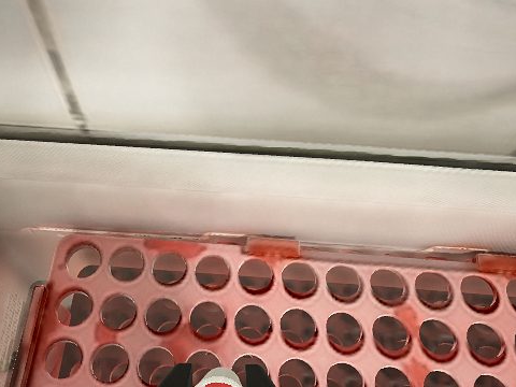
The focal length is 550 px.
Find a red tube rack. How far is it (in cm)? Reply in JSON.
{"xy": [321, 307], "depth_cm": 19.5}
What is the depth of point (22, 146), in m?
0.192
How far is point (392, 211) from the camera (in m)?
0.185
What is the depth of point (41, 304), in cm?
19.4
